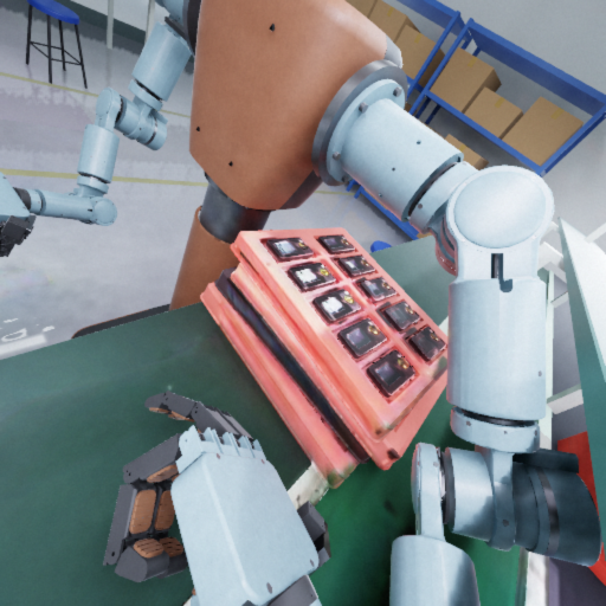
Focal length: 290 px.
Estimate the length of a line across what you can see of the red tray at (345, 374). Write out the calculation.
True size: about 38.2 cm
Opposite edges: (293, 229), (417, 401)
Size in the image = sqrt((417 - 293)^2 + (401 - 229)^2) = 212 px
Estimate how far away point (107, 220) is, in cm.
66.6
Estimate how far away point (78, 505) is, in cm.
29.6
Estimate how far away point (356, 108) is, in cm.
35.4
